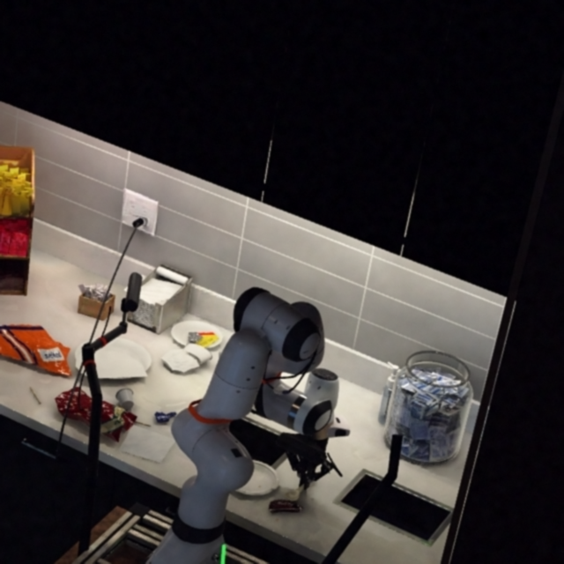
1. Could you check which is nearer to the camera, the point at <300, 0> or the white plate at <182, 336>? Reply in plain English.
the point at <300, 0>
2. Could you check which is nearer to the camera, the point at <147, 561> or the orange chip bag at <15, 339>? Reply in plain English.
the point at <147, 561>
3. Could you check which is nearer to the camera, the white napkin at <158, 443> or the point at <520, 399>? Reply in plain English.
the point at <520, 399>
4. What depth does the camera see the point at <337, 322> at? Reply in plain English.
Close to 4.77 m.
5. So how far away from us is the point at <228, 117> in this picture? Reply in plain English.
Estimated at 4.27 m.
